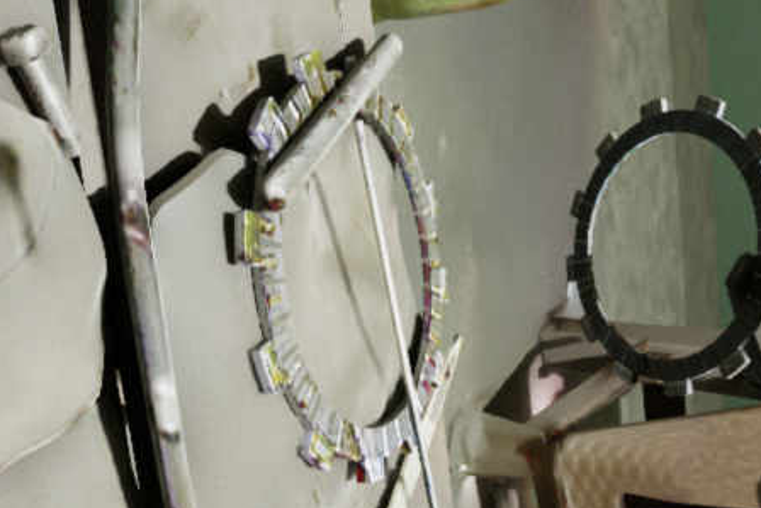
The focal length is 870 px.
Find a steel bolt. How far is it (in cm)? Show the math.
Pixel: (34, 73)
Edges: (13, 30), (75, 155)
Size in the image = sqrt((75 - 13)^2 + (155 - 30)^2) = 140 px
Physical size ≈ 2.6 cm
Depth = focal length * physical size / size in the image = 870 * 2.6 / 140 = 16.2 cm
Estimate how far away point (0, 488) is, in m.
0.17
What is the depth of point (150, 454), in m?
0.21
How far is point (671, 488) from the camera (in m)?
0.92
